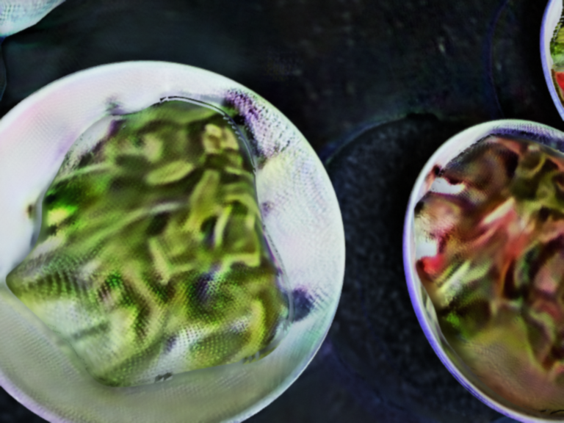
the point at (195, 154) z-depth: 26.4 cm.
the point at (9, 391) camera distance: 21.5 cm.
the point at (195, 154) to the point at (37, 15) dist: 11.1 cm.
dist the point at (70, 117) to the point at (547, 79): 28.7 cm.
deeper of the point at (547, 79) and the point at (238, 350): The point at (547, 79).
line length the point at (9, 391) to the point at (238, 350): 9.5 cm.
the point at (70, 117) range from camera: 25.9 cm.
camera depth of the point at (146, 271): 24.5 cm.
